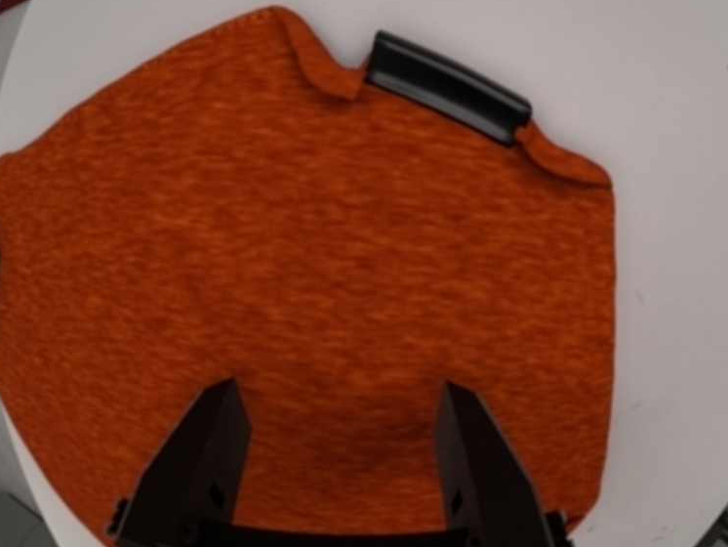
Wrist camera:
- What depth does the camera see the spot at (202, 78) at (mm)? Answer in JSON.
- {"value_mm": 89}
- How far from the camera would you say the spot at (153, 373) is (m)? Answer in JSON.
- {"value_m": 0.107}
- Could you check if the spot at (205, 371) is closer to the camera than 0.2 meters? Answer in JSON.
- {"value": true}
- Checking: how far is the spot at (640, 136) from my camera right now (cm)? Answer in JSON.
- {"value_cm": 9.5}
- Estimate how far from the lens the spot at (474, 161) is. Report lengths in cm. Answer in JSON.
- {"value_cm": 9.5}
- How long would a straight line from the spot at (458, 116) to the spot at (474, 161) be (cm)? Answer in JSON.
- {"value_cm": 1.4}
